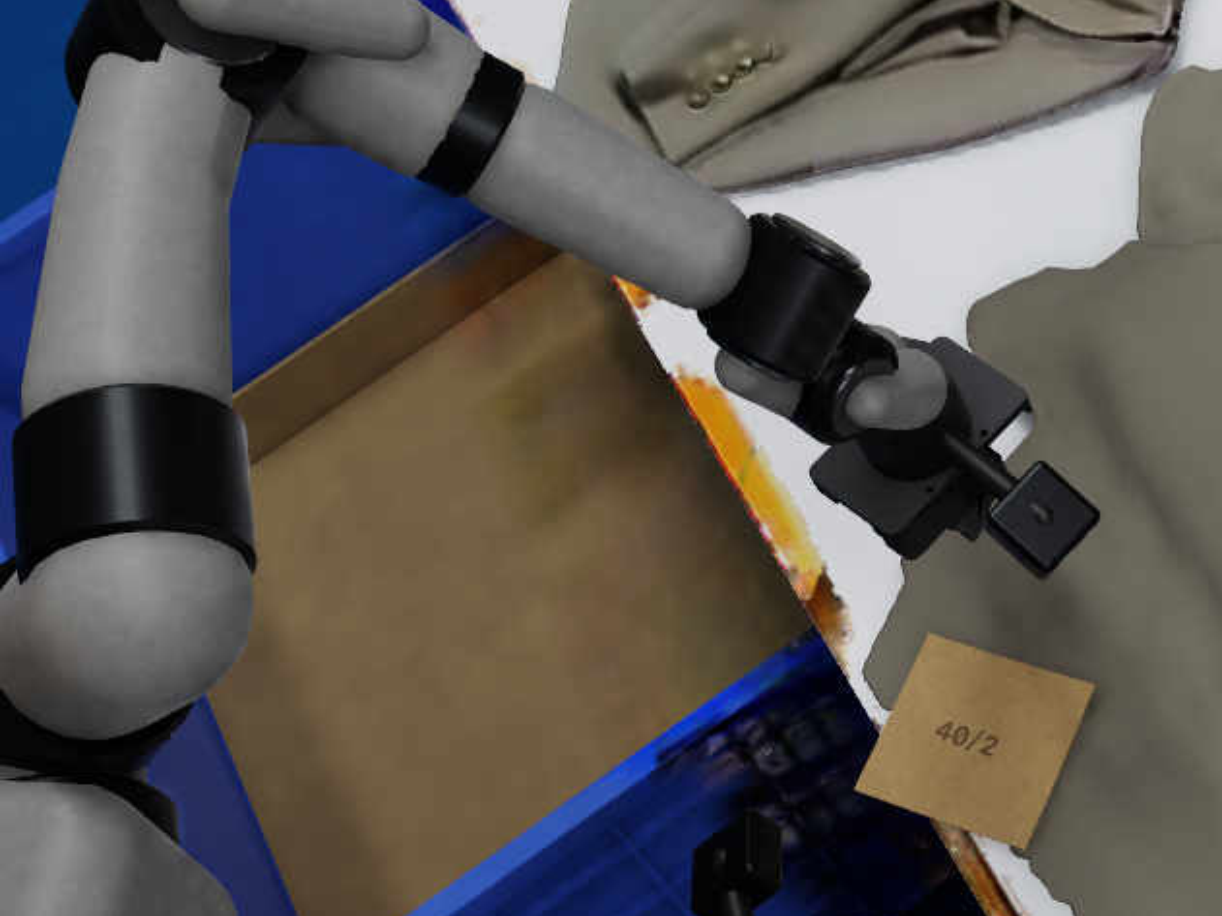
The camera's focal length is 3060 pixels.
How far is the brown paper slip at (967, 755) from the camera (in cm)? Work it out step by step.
Actual size ≈ 9.5 cm
Opposite edges: (942, 822), (1005, 656)
Size in the image = √((1005 − 942)² + (822 − 656)²) = 178 px
Distance from the camera = focal length × actual size ÷ size in the image = 3060 × 9.5 ÷ 178 = 163.3 cm
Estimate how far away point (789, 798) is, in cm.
224.7
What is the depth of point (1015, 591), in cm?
163.6
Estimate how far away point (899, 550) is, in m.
1.52
